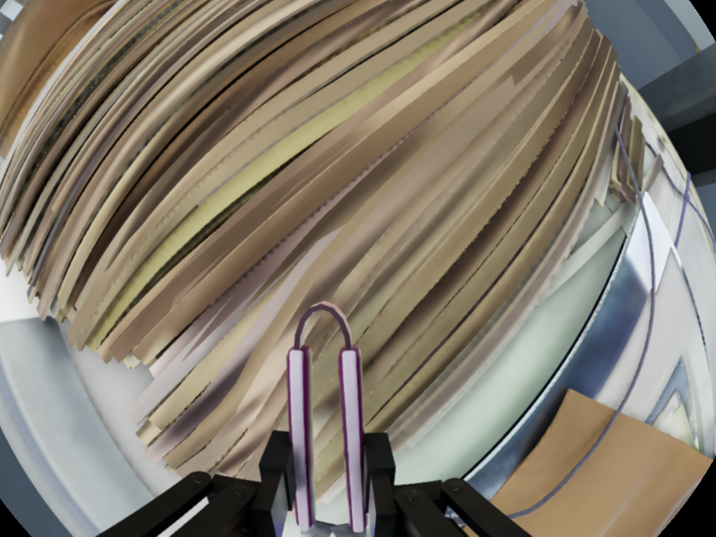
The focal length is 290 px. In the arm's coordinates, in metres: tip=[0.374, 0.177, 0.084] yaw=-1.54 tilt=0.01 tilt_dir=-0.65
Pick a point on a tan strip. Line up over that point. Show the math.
Tan strip: pixel (181, 457)
Spot straight below the gripper: (332, 411)
Offset right in the image ≈ -0.075 m
Offset up in the image ≈ -0.038 m
Image right, in the arm's axes = (cos(yaw), sin(yaw)) = (cos(-1.54), sin(-1.54)) = (0.031, -1.000)
Image up, in the arm's axes = (-sin(yaw), cos(yaw)) = (1.000, 0.031)
Move = offset right × image right + offset up × image up = -0.075 × (0.031, -1.000) + (-0.038) × (1.000, 0.031) = (-0.040, 0.074) m
New position = tip + move = (0.374, 0.177) + (-0.040, 0.074) = (0.334, 0.251) m
Distance to move = √((-0.040)² + 0.074²) = 0.084 m
Already lined up (within 0.02 m)? 0.084 ≥ 0.02, so no
